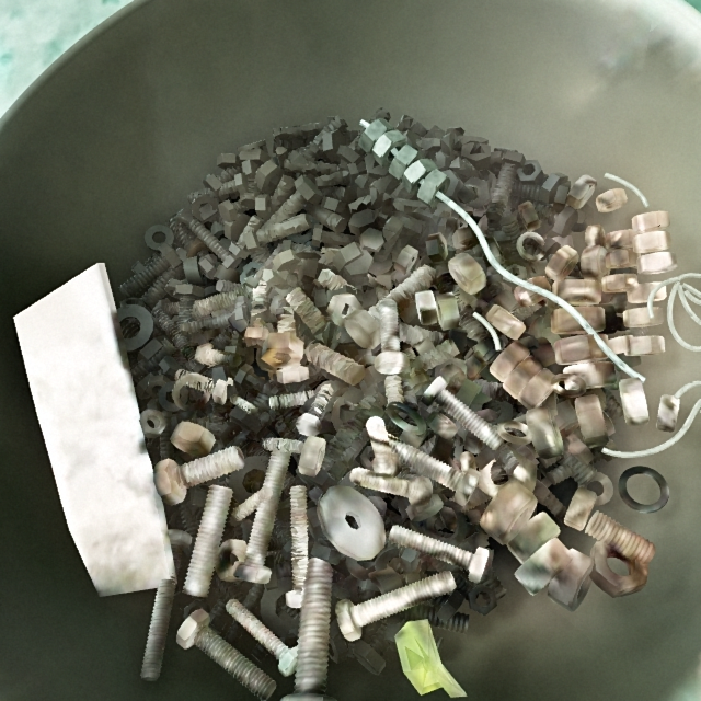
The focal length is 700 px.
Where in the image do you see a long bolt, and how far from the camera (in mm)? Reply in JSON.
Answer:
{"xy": [319, 574], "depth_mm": 264}

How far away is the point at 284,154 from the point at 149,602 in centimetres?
20.5

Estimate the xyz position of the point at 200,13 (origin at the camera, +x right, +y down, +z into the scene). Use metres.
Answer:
(-0.065, -0.146, 0.302)

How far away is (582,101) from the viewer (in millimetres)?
305

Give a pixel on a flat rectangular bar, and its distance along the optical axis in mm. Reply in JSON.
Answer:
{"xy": [114, 532], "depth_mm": 273}

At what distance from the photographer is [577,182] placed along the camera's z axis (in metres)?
0.30

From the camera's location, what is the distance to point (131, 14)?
289 millimetres

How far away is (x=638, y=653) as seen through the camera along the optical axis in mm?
225

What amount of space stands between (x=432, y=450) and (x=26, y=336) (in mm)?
170

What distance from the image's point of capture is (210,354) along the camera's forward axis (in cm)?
30.9

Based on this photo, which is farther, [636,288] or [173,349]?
[173,349]

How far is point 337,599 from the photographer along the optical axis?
10.82 inches

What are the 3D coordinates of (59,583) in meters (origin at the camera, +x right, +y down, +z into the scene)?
(-0.112, 0.089, 0.267)

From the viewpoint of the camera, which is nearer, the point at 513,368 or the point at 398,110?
the point at 513,368

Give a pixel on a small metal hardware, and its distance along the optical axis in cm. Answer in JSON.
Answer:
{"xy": [297, 320], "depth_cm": 31.5}

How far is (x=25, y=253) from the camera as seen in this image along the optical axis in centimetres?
30.0

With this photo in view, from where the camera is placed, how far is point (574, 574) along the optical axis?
0.712ft

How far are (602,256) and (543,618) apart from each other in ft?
0.49

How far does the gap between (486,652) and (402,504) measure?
0.06m

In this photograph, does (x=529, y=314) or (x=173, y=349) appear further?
(x=173, y=349)
